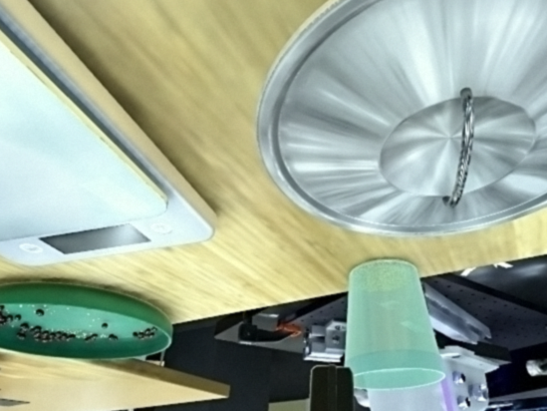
Query: the mint green cup located at (406,354) further than 35 centimeters from cam
Result: No.
Query: How much farther into the scene does the point at (410,394) lie than the point at (9,144) in cm? Use a full sentence.
Result: In this image, the point at (410,394) is behind the point at (9,144) by roughly 34.3 centimeters.
Query: How far is the point at (487,229) to the mint green cup located at (406,354) in cm? Use a full sentence.
Result: The direct distance between the point at (487,229) and the mint green cup located at (406,354) works out to 10.6 centimeters.
Query: what depth is the point at (500,164) at
[cm] Use a full sentence.
Result: As far as I can tell, the point at (500,164) is 11.9 centimeters from the camera.
Query: Work out which of the point at (517,100) and the point at (487,229) is closer to the camera. Use a full sentence.
Result: Looking at the point at (517,100) and the point at (487,229), the camera sits closer to the point at (517,100).
Query: Who's closer to the camera, the point at (467,273) or the point at (269,161)? Use a full sentence.
Result: Checking the point at (467,273) against the point at (269,161), the one with less depth is the point at (269,161).
Query: Distance between the point at (467,273) and the point at (269,161) please
[cm] Use a full sentence.
Result: Going straight from the point at (467,273) to the point at (269,161) covers 46.3 centimeters.
